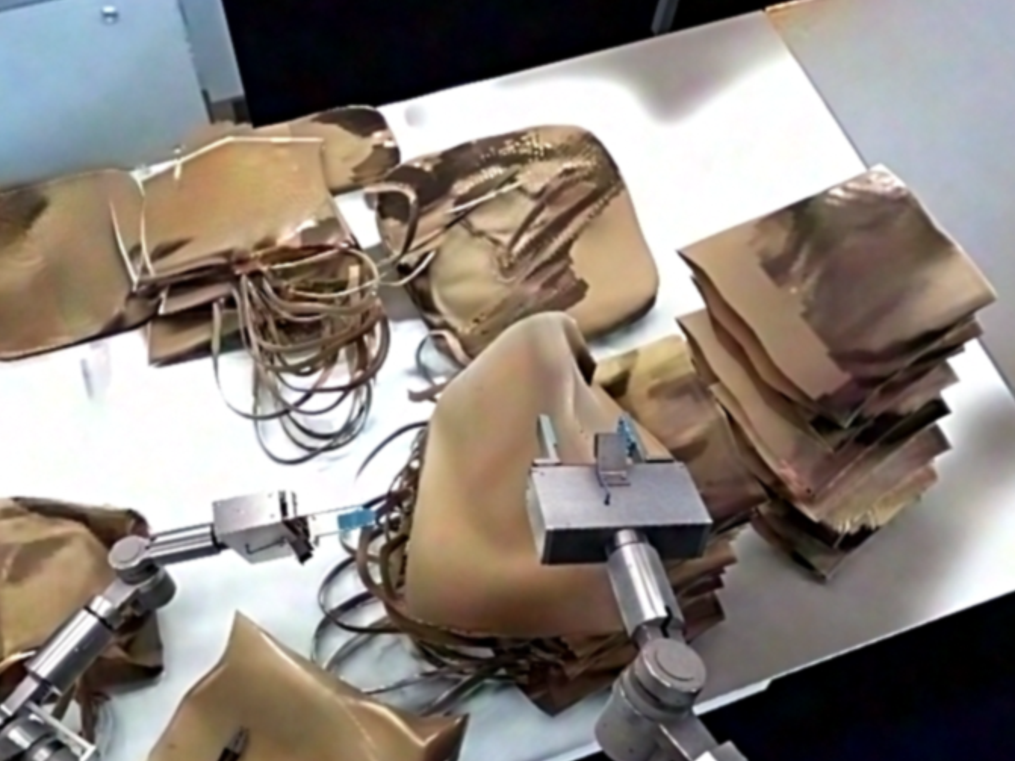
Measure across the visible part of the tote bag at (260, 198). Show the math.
Physical size ≈ 31.7 cm
Edges: (142, 228), (325, 182)
Apparent size = √((325 - 142)² + (228 - 182)²) = 189 px
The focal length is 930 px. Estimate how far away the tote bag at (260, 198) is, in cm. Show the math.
Depth = focal length · physical size / apparent size = 930 · 31.7 / 189 = 156.0 cm
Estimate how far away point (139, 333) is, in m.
1.541
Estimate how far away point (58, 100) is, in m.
1.487
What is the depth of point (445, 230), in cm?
152.5
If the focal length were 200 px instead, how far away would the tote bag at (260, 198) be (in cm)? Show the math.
Depth = focal length · physical size / apparent size = 200 · 31.7 / 189 = 33.5 cm
